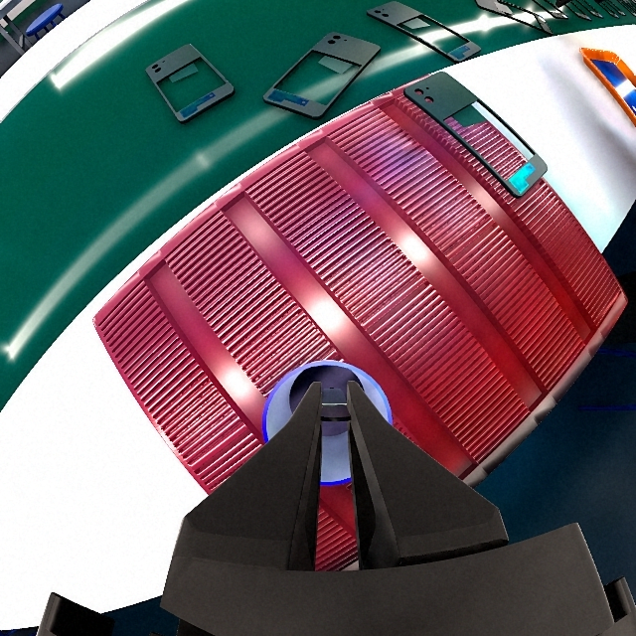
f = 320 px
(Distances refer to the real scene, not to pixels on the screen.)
line length point 351,416 to point 331,609: 6.6 cm
far object point 351,416 vs point 533,258: point 533,258
farthest of point 240,432 and point 398,8: point 398,8
depth to point 331,609: 3.1 cm
